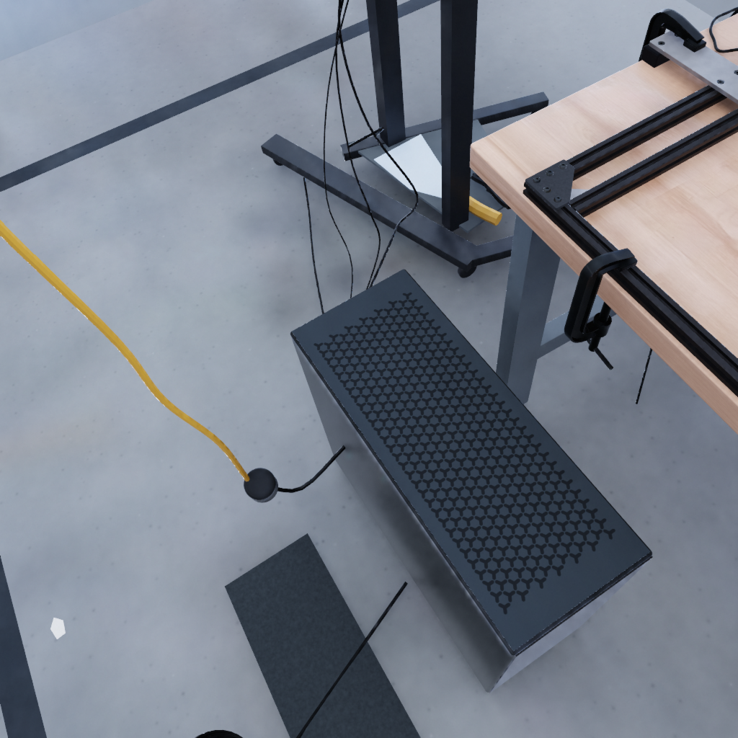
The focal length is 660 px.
Q1. Compute the depth of the computer at [460, 496] in camera coordinates.
A1. 0.90 metres

Q2. Compute the depth of the spot at pixel [232, 559] in camera coordinates.
A2. 1.46 metres

Q3. Compute the depth of the spot at pixel [425, 90] in camera coordinates.
A3. 2.22 metres

Q4. Compute the depth of the spot at pixel [229, 526] in camera coordinates.
A4. 1.50 metres

